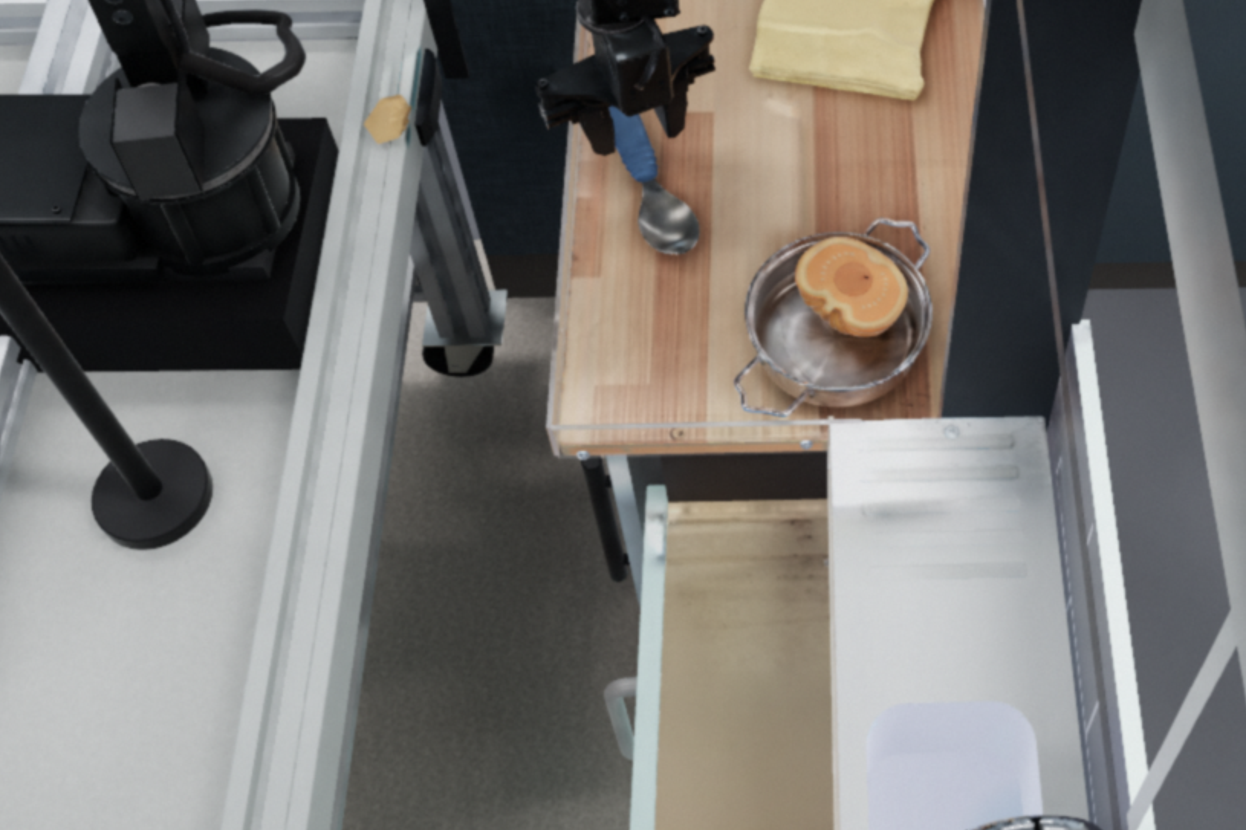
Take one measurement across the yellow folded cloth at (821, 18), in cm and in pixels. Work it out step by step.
Physical size ≈ 10.2 cm
Opposite edges: (761, 7), (923, 37)
Size in the image = sqrt((923 - 761)^2 + (37 - 7)^2) = 165 px
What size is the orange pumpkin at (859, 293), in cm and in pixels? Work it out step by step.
Physical size ≈ 6.2 cm
Opposite edges: (812, 246), (891, 324)
Size in the image = sqrt((891 - 812)^2 + (324 - 246)^2) = 111 px
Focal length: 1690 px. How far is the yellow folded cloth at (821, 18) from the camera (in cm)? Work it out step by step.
Depth = focal length * physical size / size in the image = 1690 * 10.2 / 165 = 104.5 cm
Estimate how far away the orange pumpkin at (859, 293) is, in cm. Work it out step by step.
Depth = focal length * physical size / size in the image = 1690 * 6.2 / 111 = 94.4 cm
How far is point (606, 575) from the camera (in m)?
1.38
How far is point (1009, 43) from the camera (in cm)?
63.1
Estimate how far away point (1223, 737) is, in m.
1.31
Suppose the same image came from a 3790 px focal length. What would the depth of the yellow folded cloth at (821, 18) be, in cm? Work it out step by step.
Depth = focal length * physical size / size in the image = 3790 * 10.2 / 165 = 234.3 cm
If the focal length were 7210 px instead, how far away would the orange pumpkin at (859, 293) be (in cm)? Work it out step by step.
Depth = focal length * physical size / size in the image = 7210 * 6.2 / 111 = 402.7 cm
